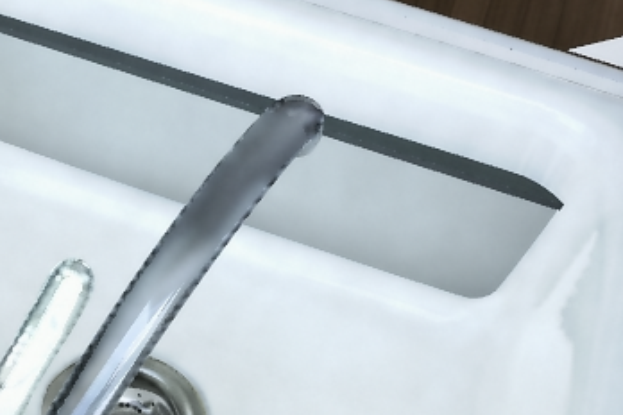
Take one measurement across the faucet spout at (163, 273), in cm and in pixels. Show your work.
Real size ≈ 2.8 cm
Endpoints: (145, 259), (191, 294)
Size in pixels = sqrt((191 - 145)^2 + (294 - 259)^2) = 58 px
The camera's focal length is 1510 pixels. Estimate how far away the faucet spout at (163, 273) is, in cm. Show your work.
Distance = focal length * real size / size in pixels = 1510 * 2.8 / 58 = 72.9 cm
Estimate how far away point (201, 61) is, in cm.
102.5
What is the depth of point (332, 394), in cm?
106.3
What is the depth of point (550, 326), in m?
0.97
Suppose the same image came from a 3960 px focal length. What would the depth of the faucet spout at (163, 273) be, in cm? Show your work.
Distance = focal length * real size / size in pixels = 3960 * 2.8 / 58 = 191.2 cm
